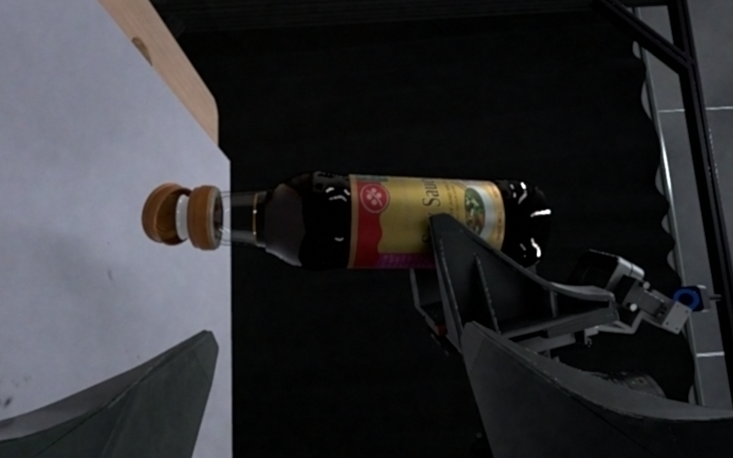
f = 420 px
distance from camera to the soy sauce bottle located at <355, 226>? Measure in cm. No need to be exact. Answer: About 25 cm.
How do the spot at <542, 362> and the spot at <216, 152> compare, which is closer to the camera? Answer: I'd say the spot at <542, 362>.
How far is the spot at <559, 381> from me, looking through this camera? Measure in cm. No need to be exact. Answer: 9 cm, roughly.
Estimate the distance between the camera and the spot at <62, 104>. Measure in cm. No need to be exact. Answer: Roughly 30 cm from the viewpoint.
